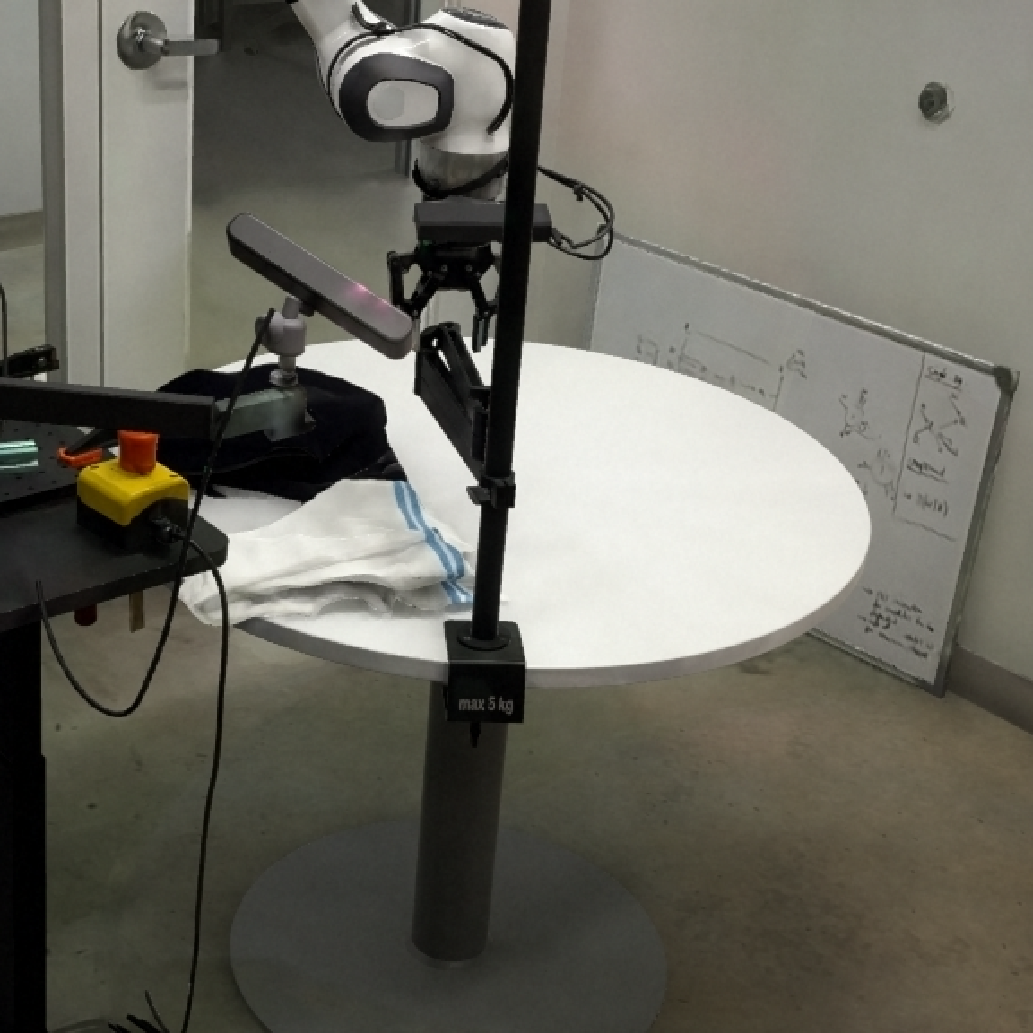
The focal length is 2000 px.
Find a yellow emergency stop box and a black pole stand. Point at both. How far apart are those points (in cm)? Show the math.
Yellow emergency stop box: pixel (133, 508), depth ≈ 183.7 cm
Black pole stand: pixel (520, 106), depth ≈ 175.9 cm
Gap in the image plane ≈ 49.9 cm
Depth gap = 183.7 − 175.9 = 7.8 cm
Total distance = √(gap in the image plane² + depth gap²) = √(49.9² + 7.8²) = 50.5 cm
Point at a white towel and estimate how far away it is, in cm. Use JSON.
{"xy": [427, 567], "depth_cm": 205.4}
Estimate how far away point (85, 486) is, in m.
1.87
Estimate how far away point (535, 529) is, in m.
2.25
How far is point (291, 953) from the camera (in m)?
2.65
